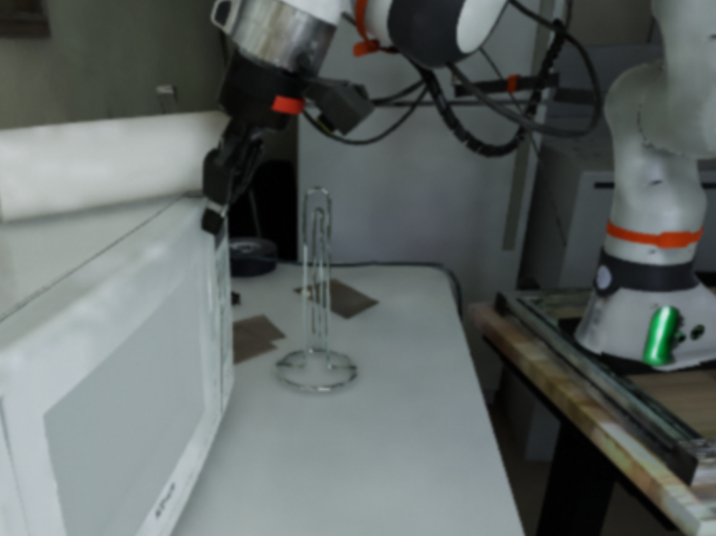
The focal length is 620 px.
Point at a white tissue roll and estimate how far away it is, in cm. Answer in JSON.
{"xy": [20, 155], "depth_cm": 56.7}
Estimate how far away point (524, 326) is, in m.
1.069
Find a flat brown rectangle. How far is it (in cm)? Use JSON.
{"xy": [356, 301], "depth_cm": 121.5}
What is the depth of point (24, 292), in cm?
42.8
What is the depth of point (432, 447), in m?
0.782
